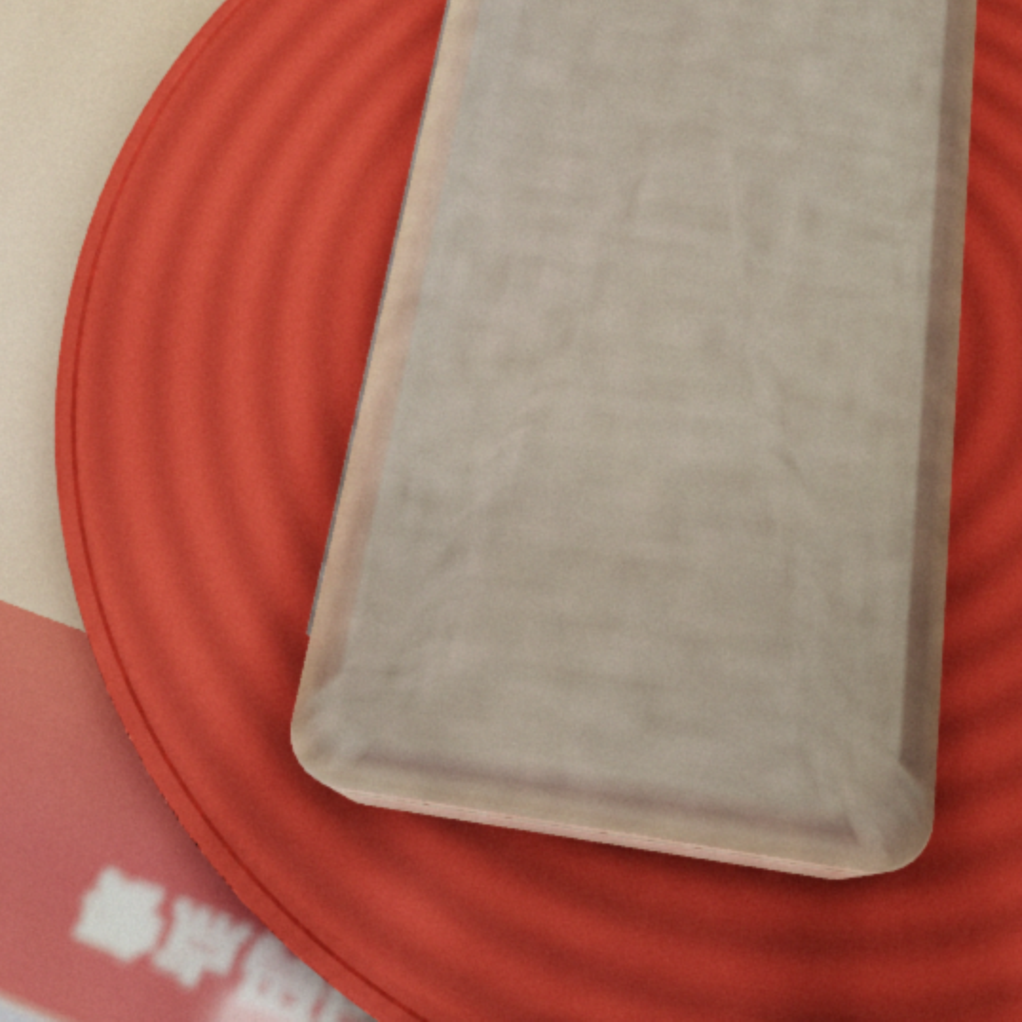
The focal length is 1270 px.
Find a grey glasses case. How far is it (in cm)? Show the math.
Position in the image: (553, 468)
Endpoints: (363, 375), (955, 406)
Apparent size = sqrt((955 - 363)^2 + (406 - 375)^2) = 593 px
Actual size: about 5.7 cm
Distance from the camera = focal length * actual size / apparent size = 1270 * 5.7 / 593 = 12.2 cm
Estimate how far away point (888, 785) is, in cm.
11.0
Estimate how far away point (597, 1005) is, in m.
0.13
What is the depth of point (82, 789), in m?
0.14
